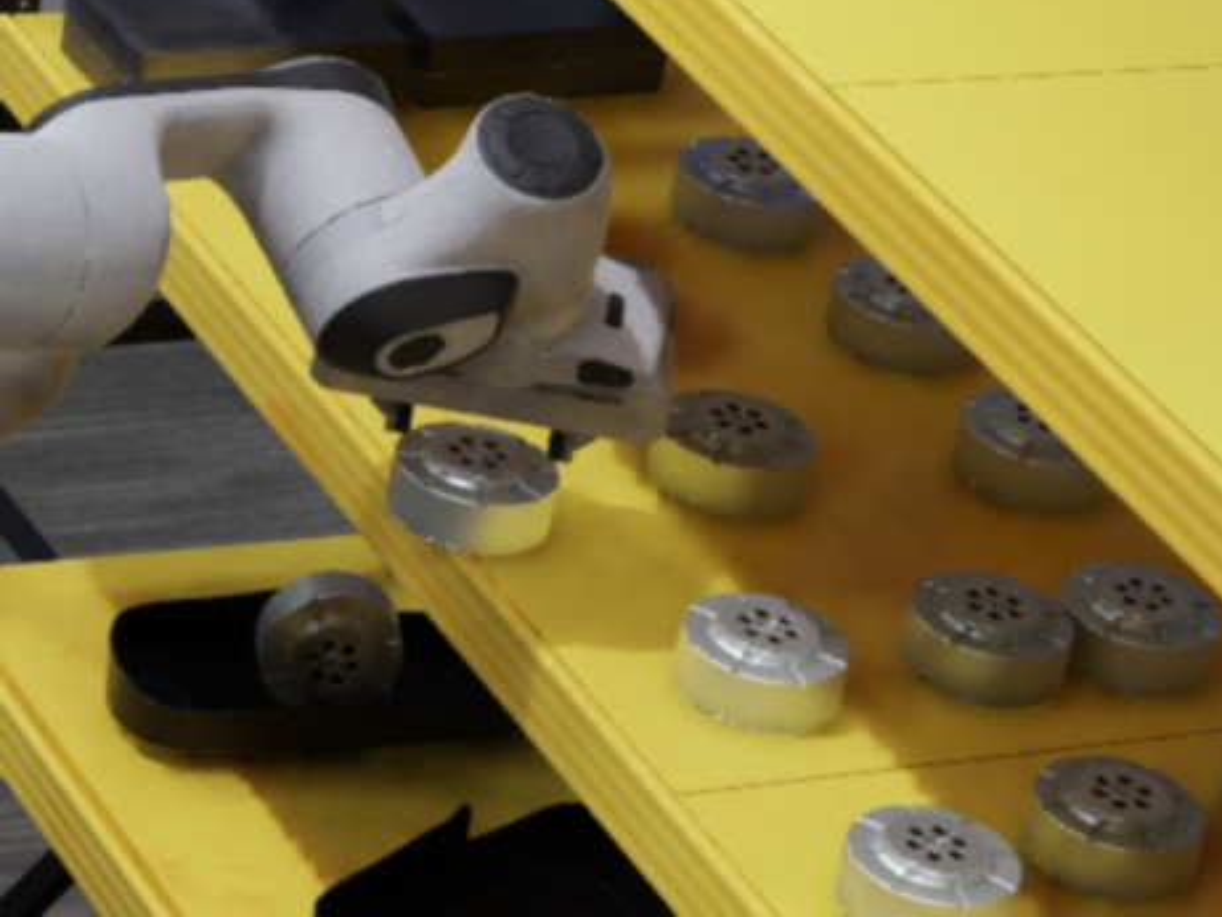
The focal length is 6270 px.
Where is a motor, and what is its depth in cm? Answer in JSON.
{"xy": [497, 481], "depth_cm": 347.4}
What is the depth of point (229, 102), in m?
3.280
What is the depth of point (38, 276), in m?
3.070
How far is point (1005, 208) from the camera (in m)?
3.025
